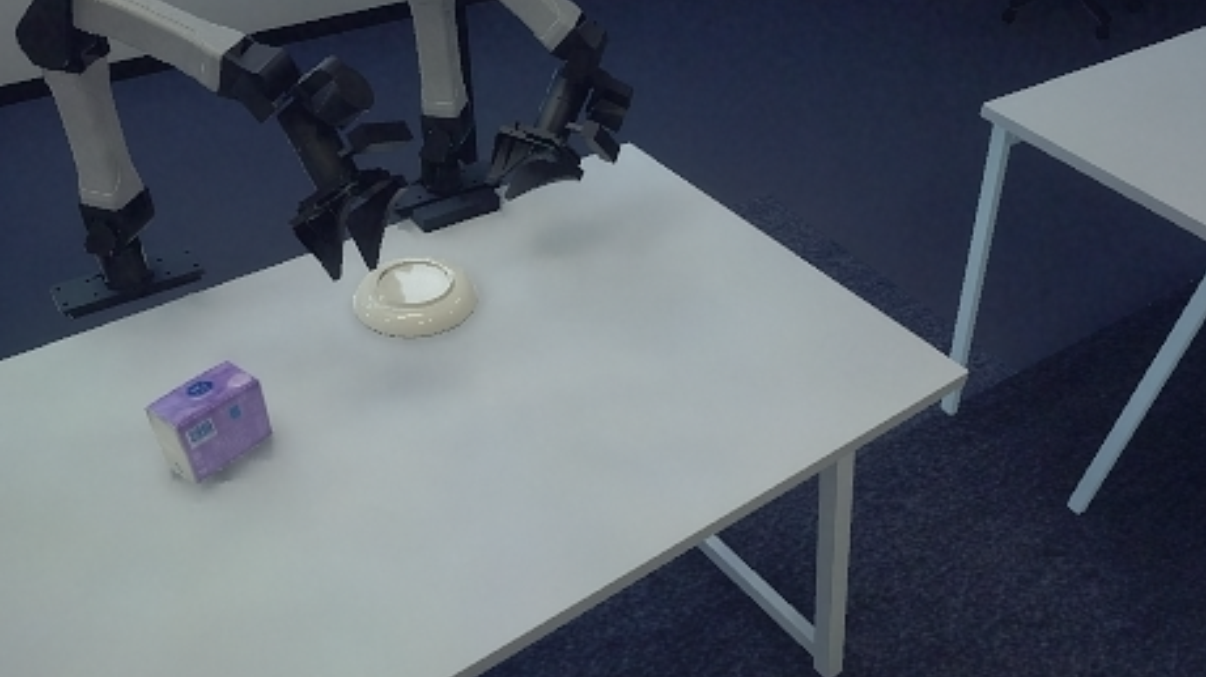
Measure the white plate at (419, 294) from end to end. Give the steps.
Real size ≈ 17.9 cm
Edge pixels: (353, 296), (478, 296)
Size in pixels = 478 - 353 = 125 px
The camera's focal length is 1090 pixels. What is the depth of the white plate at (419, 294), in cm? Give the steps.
Depth = focal length * real size / size in pixels = 1090 * 17.9 / 125 = 156.1 cm
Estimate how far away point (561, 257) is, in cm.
172.5
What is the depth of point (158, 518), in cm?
129.1
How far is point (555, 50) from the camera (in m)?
1.58
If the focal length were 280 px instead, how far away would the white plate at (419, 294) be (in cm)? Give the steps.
Depth = focal length * real size / size in pixels = 280 * 17.9 / 125 = 40.1 cm
